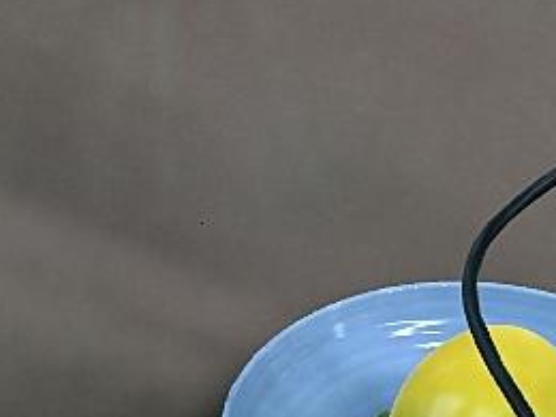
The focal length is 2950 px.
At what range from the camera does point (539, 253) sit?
1.266 m

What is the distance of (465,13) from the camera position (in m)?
1.411

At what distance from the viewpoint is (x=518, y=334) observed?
43.91 inches

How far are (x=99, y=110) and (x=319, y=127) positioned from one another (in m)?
0.100

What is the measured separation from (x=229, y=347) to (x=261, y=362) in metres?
0.049

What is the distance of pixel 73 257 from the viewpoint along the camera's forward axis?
1254 millimetres

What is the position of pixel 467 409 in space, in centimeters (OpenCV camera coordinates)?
(6.9, 7.3, 108.0)

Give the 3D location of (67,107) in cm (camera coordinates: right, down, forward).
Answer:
(-9.6, -4.6, 134.0)

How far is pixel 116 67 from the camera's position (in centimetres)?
136.7

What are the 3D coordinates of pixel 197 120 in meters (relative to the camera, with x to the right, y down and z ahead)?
(-0.036, -0.040, 1.335)

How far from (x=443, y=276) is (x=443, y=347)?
0.142 m

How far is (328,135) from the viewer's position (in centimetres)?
132.9

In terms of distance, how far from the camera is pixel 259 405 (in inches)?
45.53

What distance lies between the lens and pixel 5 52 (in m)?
1.374

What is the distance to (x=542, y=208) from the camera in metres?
1.291
